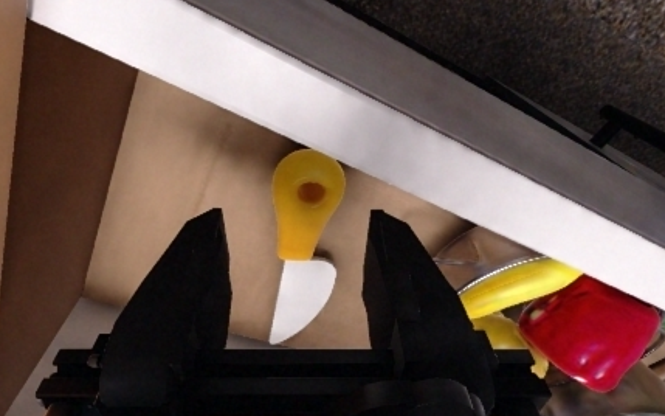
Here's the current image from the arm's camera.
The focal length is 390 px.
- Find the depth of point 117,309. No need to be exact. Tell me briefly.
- Maybe 18 cm.
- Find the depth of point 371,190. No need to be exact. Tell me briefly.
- Maybe 16 cm.
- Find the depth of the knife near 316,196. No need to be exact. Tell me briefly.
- Maybe 14 cm.
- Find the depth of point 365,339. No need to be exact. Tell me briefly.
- Maybe 22 cm.
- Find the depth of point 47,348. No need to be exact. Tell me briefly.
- Maybe 15 cm.
